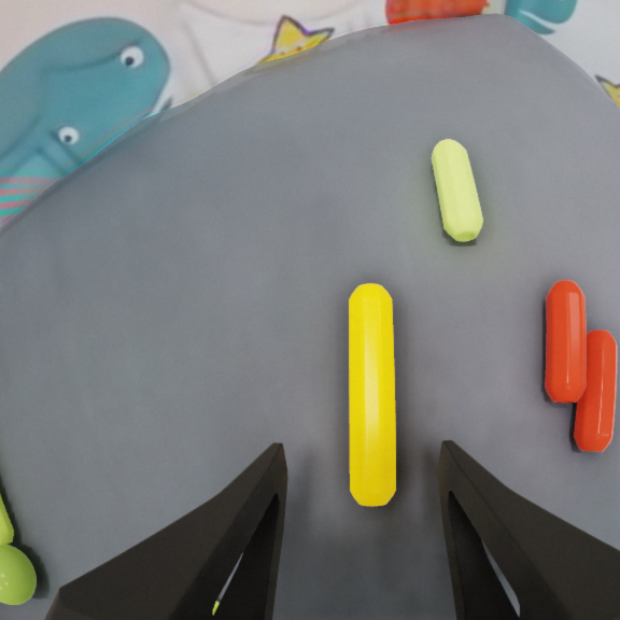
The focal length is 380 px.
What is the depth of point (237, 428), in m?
0.154
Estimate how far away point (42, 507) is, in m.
0.140
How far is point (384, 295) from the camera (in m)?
0.153
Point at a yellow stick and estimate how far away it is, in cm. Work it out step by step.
Position in the image: (376, 419)
Edges: (371, 283), (373, 505)
Apparent size = sqrt((373 - 371)^2 + (505 - 283)^2) = 222 px
Real size: about 8.7 cm
Depth = focal length * real size / apparent size = 380 * 8.7 / 222 = 14.9 cm
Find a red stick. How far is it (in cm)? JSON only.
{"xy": [603, 374], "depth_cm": 13.8}
